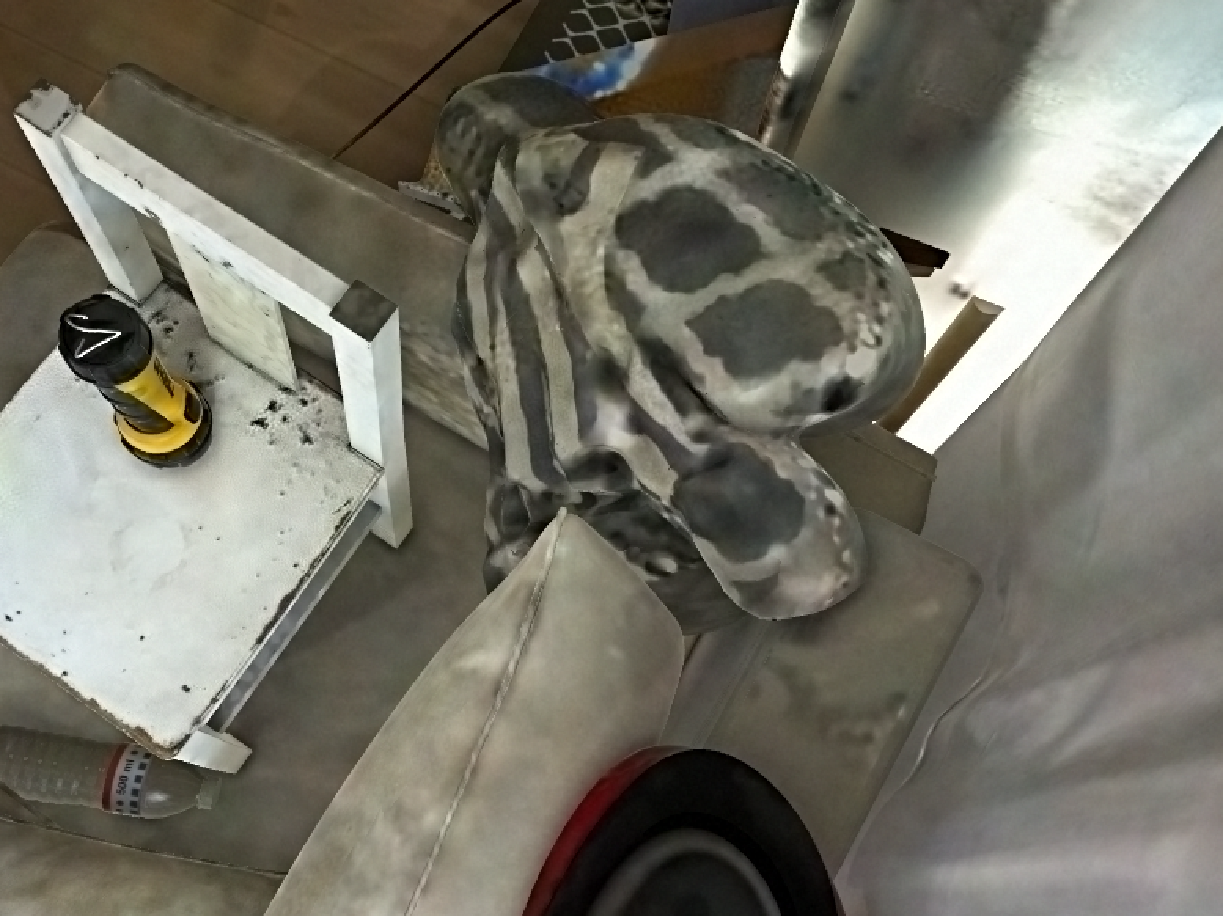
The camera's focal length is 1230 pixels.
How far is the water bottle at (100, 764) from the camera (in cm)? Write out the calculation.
Physical span ≈ 5.8 cm
Edges: (94, 807), (104, 741)
Span in the image = √((104 − 94)² + (807 − 741)²) = 67 px
Depth = focal length × physical span / span in the image = 1230 × 5.8 / 67 = 106.5 cm
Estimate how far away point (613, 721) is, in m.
0.798
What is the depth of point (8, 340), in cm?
123.2
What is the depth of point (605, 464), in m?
0.896
